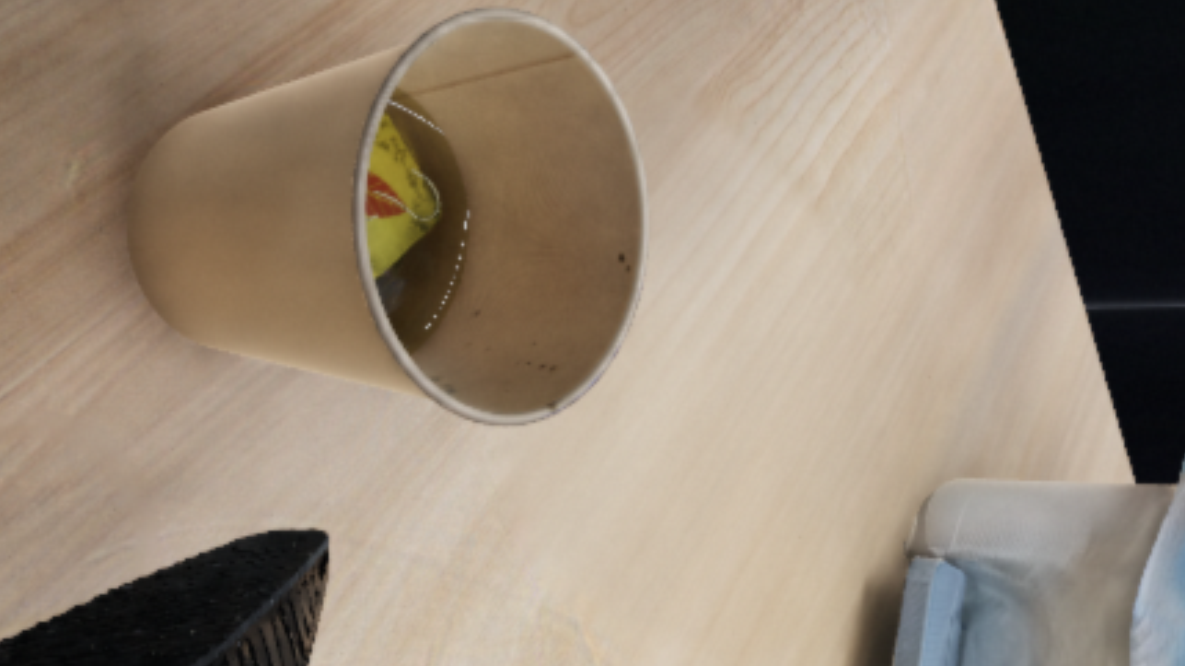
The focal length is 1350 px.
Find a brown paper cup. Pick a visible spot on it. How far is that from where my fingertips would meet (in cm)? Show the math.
Where the fingertips would meet: pixel (328, 229), depth ≈ 20.2 cm
Brown paper cup: pixel (551, 302), depth ≈ 27.5 cm
Forward = object depth − fingertip depth = 27.5 − 20.2 = 7.3 cm
Right of the fingertips ≈ 2.2 cm
Down from the fingertips ≈ 1.6 cm
Straight-line distance = √(forward² + right² + down²) = √(7.3² + 2.2² + 1.6²) = 7.8 cm
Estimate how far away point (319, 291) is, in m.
0.23
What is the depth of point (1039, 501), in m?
0.52
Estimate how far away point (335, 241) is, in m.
0.22
